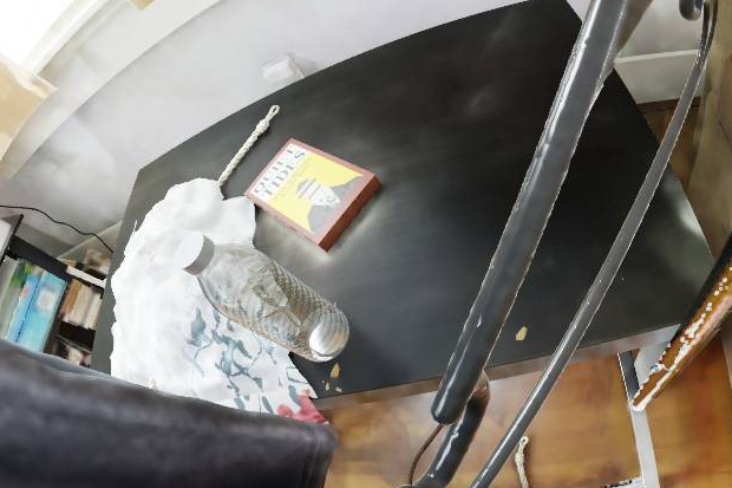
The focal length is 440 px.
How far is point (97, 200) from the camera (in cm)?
122.2
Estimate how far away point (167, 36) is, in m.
0.735
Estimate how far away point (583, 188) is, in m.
0.416
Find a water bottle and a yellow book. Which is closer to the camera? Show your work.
Water bottle: at (260, 286), depth ≈ 31.4 cm
Yellow book: at (324, 193), depth ≈ 51.0 cm
Compare the depths: 31.4 < 51.0
Closer: water bottle
